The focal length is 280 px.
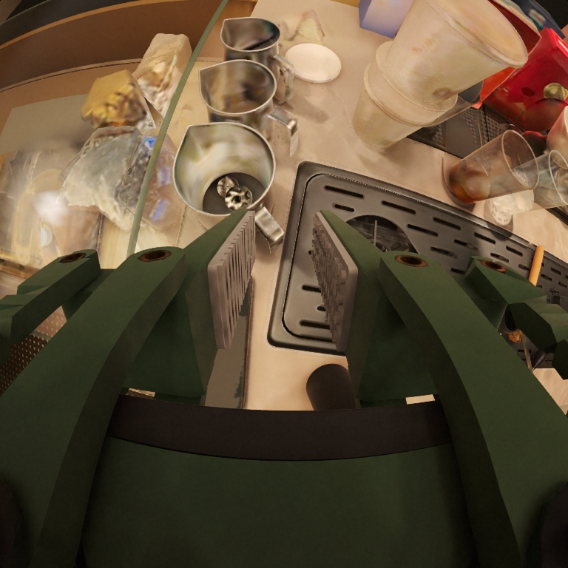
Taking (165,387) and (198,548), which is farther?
(165,387)

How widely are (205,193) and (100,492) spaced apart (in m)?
0.283

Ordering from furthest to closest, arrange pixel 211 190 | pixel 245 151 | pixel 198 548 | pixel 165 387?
pixel 211 190 → pixel 245 151 → pixel 165 387 → pixel 198 548

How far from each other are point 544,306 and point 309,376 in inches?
10.55

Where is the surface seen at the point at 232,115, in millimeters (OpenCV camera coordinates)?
(-38, -123, 174)

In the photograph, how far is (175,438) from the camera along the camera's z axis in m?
0.019

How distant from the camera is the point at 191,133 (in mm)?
172

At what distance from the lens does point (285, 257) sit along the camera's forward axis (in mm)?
275

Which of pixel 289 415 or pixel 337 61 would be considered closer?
pixel 289 415

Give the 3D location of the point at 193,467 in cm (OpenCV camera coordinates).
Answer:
(-0.7, 1.3, 1.6)

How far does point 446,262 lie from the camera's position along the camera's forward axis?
292mm

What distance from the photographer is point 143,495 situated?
0.013 metres

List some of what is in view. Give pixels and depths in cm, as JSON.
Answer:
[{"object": "tall container", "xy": [421, 51], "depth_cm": 12.3}, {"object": "stainless steel milk pitcher", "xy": [247, 164], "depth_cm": 24.9}]

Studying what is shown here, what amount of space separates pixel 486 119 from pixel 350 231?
43.3 cm

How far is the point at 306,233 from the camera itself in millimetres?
277

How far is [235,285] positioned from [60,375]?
0.185 ft

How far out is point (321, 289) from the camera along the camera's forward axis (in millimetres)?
88

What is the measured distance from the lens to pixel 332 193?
27.8 centimetres
